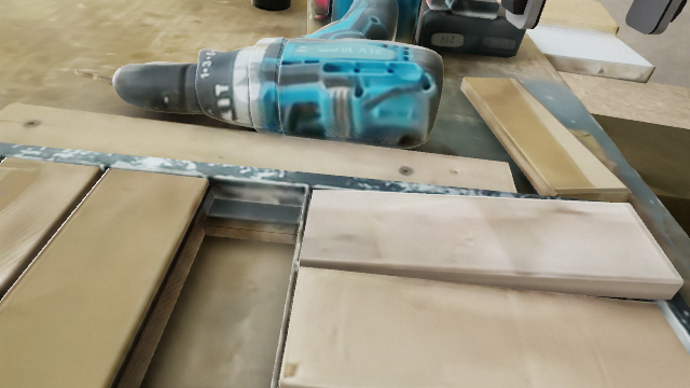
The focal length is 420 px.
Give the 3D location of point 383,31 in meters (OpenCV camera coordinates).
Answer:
(0.027, -0.114, 0.296)

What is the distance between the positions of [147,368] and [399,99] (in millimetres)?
167

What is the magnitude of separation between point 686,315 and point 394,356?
0.382 ft

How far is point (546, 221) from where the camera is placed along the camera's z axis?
0.184 meters

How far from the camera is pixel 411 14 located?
0.333 m

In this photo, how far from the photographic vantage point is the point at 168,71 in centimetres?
24.5

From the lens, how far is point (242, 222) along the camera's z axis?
0.195 m

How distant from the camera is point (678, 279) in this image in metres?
0.160

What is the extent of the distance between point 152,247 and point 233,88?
0.351 ft

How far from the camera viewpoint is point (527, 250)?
171mm

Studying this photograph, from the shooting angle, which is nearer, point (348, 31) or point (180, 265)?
point (180, 265)

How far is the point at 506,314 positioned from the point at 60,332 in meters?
0.152

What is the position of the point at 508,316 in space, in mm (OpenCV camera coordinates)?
(60, 45, 155)

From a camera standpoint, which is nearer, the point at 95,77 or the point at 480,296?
the point at 480,296

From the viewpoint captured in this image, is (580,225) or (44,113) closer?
(580,225)

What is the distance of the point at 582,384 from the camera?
0.137m

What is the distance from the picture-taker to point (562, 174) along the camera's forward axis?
24.4cm
